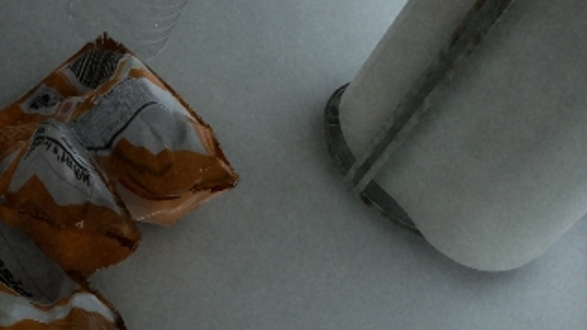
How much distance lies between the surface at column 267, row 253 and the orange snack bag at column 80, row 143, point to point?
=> 13.5 cm
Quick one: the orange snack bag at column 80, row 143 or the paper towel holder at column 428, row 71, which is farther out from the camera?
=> The paper towel holder
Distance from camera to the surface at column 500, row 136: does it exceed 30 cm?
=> Yes
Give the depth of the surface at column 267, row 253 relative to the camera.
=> 57.5 cm
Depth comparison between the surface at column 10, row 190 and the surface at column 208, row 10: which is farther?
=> The surface at column 208, row 10
